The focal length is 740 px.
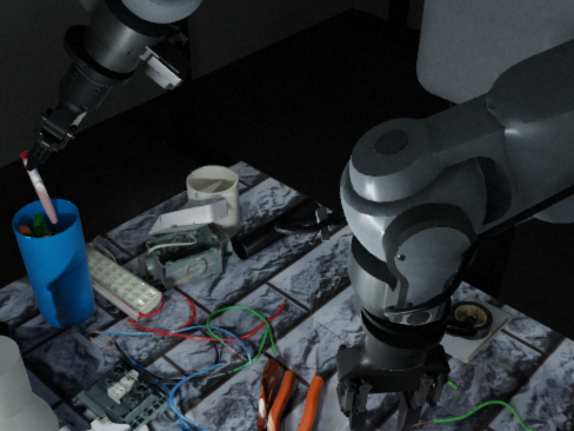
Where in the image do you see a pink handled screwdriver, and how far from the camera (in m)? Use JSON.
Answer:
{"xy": [52, 216], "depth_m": 0.936}

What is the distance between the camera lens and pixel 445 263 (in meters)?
0.463

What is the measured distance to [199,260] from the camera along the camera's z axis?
1.070m

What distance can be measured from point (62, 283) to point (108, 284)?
103 mm

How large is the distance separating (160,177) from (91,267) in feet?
5.084

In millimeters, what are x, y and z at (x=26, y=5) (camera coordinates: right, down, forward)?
(-865, -697, 2450)

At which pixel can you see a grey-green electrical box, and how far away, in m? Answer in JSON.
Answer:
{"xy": [192, 262], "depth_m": 1.065}

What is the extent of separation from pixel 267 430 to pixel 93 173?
1.911 metres

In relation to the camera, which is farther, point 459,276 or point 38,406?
point 38,406

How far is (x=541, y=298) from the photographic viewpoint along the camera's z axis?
7.035ft

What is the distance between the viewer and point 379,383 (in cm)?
61.7

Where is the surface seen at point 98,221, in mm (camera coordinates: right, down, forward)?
(-615, 21, 2400)

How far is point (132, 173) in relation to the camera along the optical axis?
261.9cm

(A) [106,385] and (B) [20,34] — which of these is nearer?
(A) [106,385]

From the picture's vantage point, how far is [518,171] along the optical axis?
0.465 m

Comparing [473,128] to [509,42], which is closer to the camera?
[473,128]

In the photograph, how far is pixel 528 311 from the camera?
6.897 feet

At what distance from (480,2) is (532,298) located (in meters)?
1.426

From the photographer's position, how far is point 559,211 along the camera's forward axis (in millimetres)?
476
